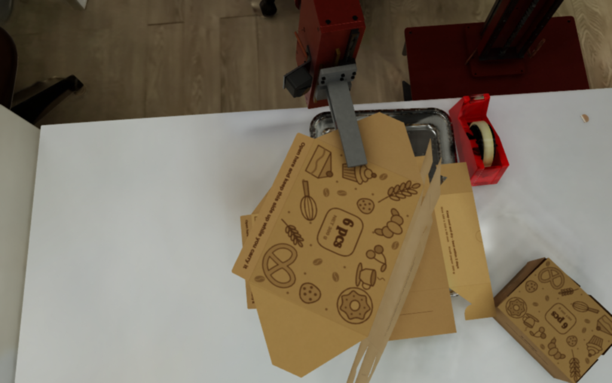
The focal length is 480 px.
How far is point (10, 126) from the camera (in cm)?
93.5
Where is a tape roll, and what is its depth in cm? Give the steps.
Location: (487, 152)
Edge pixels: (477, 121), (493, 160)
Apparent size = sqrt((493 - 477)^2 + (160 - 121)^2) = 42 px
Physical size: about 7.6 cm
Distance from the camera = focal length * physical size / apparent size = 480 * 7.6 / 42 = 86.9 cm
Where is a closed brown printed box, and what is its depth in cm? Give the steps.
Location: (544, 313)
Edge pixels: (525, 350), (583, 290)
Apparent size = sqrt((583 - 525)^2 + (350 - 290)^2) = 83 px
Physical size: about 14.2 cm
Distance from the camera = focal length * physical size / apparent size = 480 * 14.2 / 83 = 82.1 cm
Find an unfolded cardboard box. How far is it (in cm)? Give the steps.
Location: (354, 274)
Edge pixels: (281, 369), (393, 117)
Apparent size = sqrt((393 - 281)^2 + (369 - 117)^2) = 276 px
Physical size: about 27.5 cm
Distance from the camera = focal length * physical size / apparent size = 480 * 27.5 / 276 = 47.8 cm
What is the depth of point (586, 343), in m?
0.78
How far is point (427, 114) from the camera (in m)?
0.94
